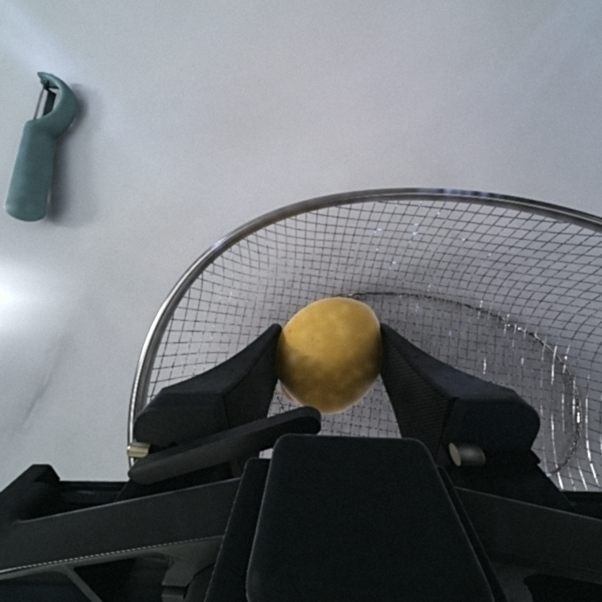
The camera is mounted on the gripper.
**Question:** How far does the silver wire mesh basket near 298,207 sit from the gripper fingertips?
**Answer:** I'd put it at 7.7 centimeters.

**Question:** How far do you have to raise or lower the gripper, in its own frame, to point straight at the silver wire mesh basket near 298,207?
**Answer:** You'd move 7.5 centimeters up.

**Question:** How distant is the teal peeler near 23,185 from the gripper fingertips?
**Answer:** Something like 28.5 centimeters.

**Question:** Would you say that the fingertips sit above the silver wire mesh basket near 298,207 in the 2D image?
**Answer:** No.

